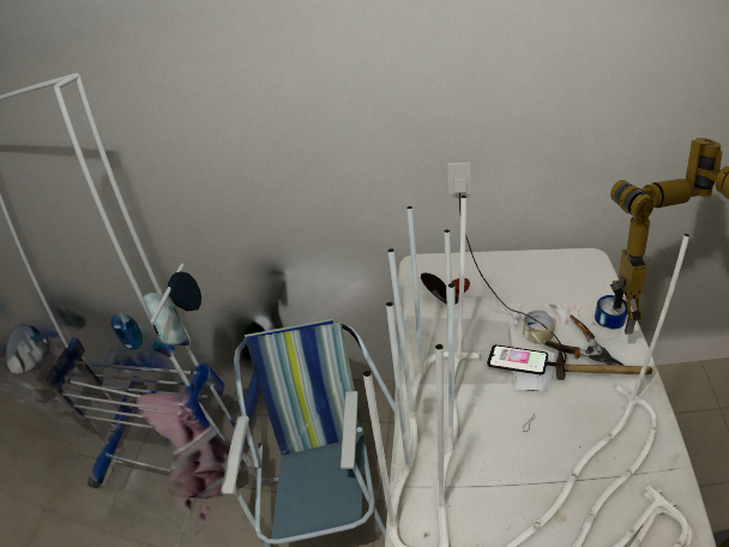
Straight-line distance, the folding beach chair at (x=291, y=376) to point (x=356, y=329): 0.59 meters.
Comparing the folding beach chair at (x=291, y=376) and point (x=356, y=329), the more distant object is point (x=356, y=329).
The real-world distance between point (x=369, y=457) and point (x=291, y=110) is approximately 1.38 meters.
The depth of point (x=369, y=457) minus the depth of point (x=277, y=20) comes out to 0.60 meters.
Relative to the camera, point (x=450, y=104) sits at a depth of 1.45 meters.
The range from the camera to point (x=238, y=53) is 1.41 meters.
